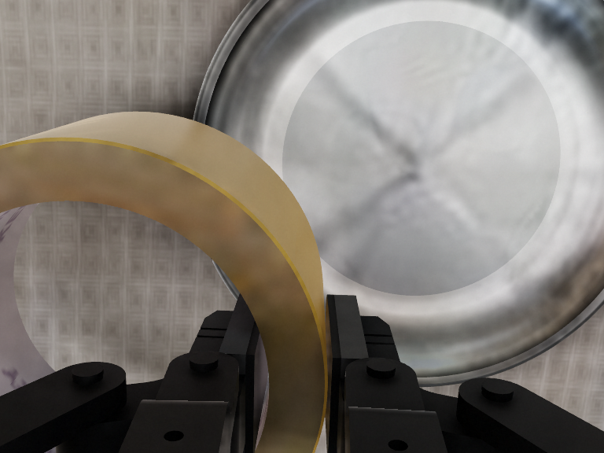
(1) Compared with the spot at pixel (112, 347), is the spot at pixel (23, 391) farther from the camera?
Solution: Nope.
(2) Judging from the image, how far is the spot at pixel (158, 211) from the spot at pixel (73, 306)?
Solution: 114 millimeters.
(3) When you look at this picture and think about how far things are from the camera, which would you say is nearer, the spot at pixel (158, 211) or the spot at pixel (73, 306)?
Solution: The spot at pixel (158, 211).
(4) Please report the distance between the lens and the spot at pixel (351, 282).
Solution: 218 millimeters.
(5) In this picture, how far from the camera is the spot at pixel (242, 185)?
Solution: 137 millimeters.
(6) the depth at the spot at pixel (269, 178)?
Solution: 163 millimeters.
(7) Measure the spot at pixel (23, 391) to the spot at pixel (242, 185), straight line.
Solution: 56 millimeters.
(8) What is the distance between the spot at pixel (351, 282) and the spot at pixel (112, 347), measured point to point?
Solution: 84 millimeters.
